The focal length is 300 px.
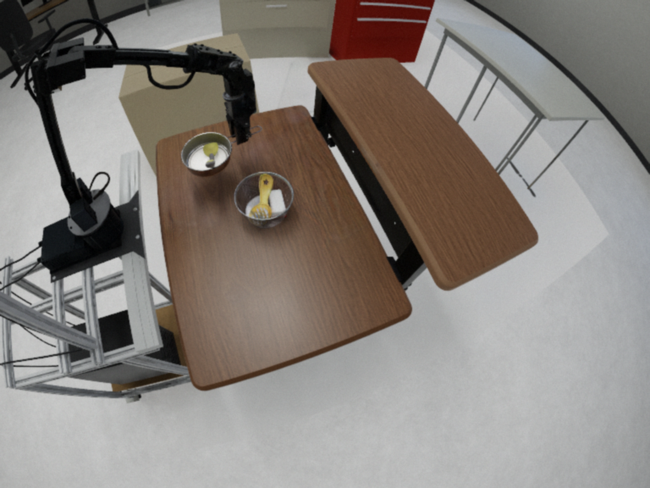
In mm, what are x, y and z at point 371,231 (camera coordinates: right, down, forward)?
(94, -24, 592)

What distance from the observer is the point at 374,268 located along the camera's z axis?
555mm

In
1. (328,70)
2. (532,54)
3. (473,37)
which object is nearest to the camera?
(328,70)

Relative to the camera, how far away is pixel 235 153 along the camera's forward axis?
0.654m

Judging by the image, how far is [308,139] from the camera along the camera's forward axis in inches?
27.36

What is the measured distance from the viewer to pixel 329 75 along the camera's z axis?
0.622m

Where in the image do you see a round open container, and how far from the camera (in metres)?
(247, 197), 0.586 metres

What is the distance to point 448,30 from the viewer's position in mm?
1059

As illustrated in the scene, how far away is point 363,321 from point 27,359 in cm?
66.3

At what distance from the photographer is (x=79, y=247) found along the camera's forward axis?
43.0cm

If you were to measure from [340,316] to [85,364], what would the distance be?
19.45 inches

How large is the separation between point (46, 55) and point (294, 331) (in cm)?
56.4

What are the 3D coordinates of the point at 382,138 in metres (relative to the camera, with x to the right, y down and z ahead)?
(0.109, -0.198, 0.534)

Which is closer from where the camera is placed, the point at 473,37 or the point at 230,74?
the point at 230,74

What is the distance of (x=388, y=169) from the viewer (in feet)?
1.630

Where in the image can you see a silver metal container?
(190, 158)

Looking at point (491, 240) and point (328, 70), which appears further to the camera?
point (328, 70)

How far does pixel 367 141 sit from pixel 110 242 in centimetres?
52.7

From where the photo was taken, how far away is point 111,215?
18.00 inches
